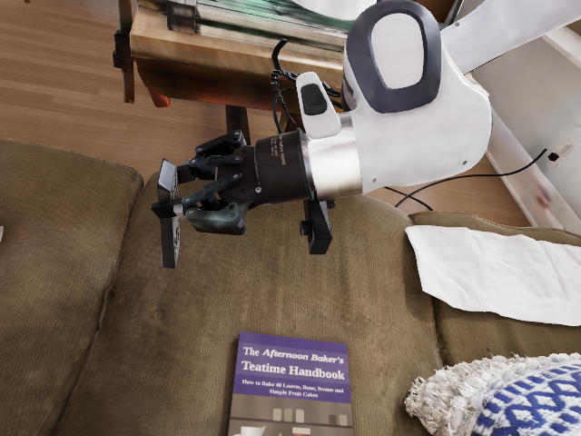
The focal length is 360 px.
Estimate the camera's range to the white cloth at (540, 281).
~69.0 cm
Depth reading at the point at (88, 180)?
~61.4 cm
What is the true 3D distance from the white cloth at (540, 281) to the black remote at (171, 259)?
~67.0 cm
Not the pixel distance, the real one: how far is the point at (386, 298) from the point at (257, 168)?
~36.0 cm
